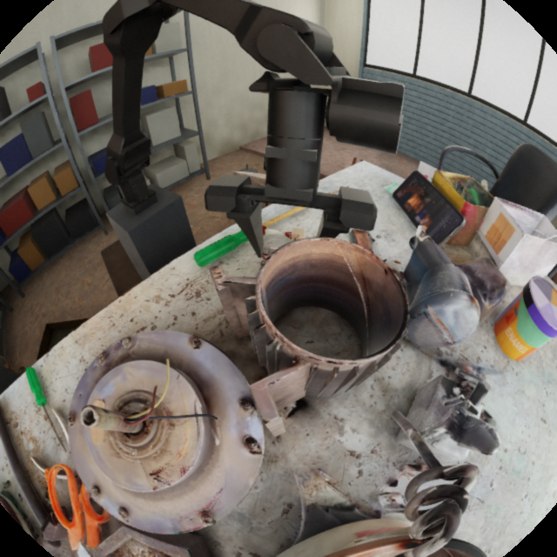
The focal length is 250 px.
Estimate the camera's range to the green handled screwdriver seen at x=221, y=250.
34.1 centimetres.

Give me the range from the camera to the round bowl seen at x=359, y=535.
10.3 centimetres.

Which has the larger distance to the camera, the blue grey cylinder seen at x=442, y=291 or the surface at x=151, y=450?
The blue grey cylinder seen at x=442, y=291.

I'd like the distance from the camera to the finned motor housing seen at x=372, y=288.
22.7 centimetres.

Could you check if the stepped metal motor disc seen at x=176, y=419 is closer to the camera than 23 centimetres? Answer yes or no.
Yes.

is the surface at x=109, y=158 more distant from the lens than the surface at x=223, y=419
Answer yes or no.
Yes.

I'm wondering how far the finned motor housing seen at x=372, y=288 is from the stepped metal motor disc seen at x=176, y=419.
20.5 centimetres.

